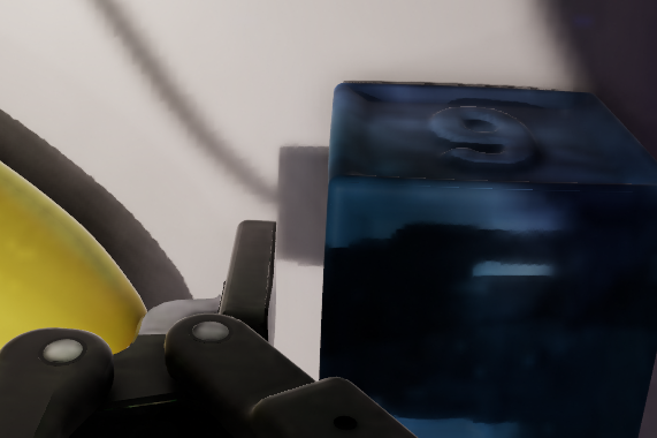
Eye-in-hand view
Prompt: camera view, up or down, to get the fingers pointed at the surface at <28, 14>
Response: up

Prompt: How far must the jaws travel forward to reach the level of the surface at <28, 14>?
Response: 3.0 cm

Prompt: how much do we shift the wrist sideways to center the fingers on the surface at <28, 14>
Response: left 9.2 cm

